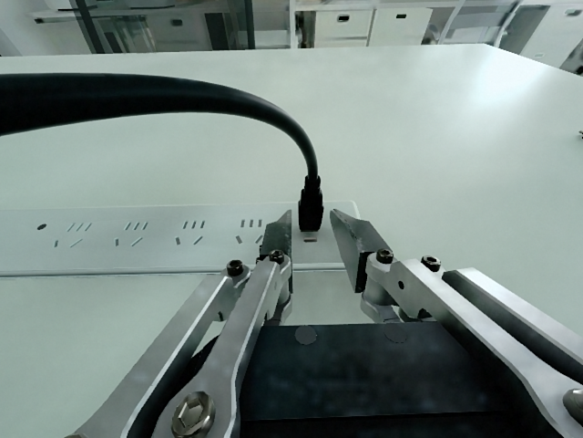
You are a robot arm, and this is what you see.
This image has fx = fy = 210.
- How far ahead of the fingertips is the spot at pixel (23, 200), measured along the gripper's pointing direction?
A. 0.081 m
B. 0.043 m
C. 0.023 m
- B
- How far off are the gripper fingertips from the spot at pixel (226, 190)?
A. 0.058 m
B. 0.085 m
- B
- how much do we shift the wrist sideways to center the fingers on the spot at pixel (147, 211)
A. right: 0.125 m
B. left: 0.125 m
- B
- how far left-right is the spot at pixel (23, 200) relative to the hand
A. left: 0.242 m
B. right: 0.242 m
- A
